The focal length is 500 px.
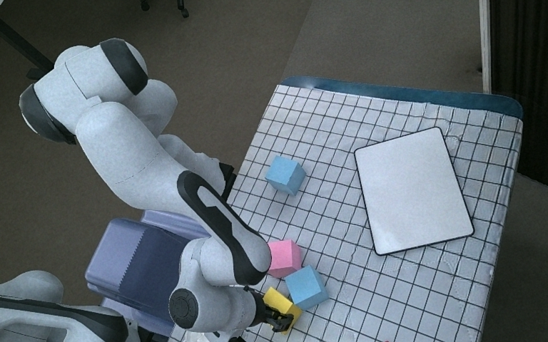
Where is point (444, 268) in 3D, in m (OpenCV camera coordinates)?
(0.379, 0.216, 1.103)

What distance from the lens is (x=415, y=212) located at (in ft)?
3.87

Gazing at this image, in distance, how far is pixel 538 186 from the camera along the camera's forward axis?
159.2 cm

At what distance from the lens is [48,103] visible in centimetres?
79.6

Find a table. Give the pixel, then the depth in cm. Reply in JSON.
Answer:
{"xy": [506, 107], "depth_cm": 122.1}

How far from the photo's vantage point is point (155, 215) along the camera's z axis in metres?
1.93

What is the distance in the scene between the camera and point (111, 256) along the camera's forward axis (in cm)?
143.6

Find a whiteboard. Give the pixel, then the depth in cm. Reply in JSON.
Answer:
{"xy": [402, 169], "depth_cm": 124.4}

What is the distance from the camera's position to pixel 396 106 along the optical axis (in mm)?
1338

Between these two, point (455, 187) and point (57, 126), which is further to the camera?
point (455, 187)

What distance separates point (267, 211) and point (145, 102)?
0.45 m

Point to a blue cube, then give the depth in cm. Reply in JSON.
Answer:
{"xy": [299, 283], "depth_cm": 114.1}

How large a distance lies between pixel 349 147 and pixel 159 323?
92.1 cm

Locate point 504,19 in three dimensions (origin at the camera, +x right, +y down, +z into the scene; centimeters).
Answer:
(49.6, -32.7, 107.2)

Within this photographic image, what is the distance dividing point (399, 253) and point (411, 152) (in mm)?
263

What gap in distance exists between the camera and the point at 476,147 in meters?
1.20

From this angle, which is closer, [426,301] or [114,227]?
[426,301]

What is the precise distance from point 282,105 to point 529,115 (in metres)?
0.67

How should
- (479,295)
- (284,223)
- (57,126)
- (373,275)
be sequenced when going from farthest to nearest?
(284,223), (373,275), (479,295), (57,126)

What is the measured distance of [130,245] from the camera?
142.8 cm
